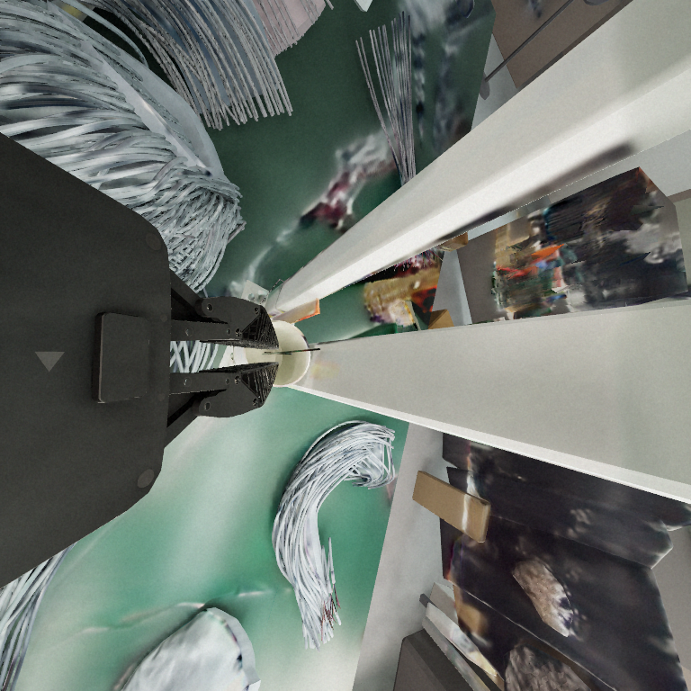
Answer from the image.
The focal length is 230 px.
camera-to-white upright posts @ x=632, y=367 distance: 8 centimetres.
shallower of point x=106, y=521 and the piled grey cables @ x=89, y=135: Point x=106, y=521.
further back: point x=367, y=511 or point x=286, y=454: Point x=367, y=511.
point x=411, y=417 depth from viewpoint: 14 centimetres.
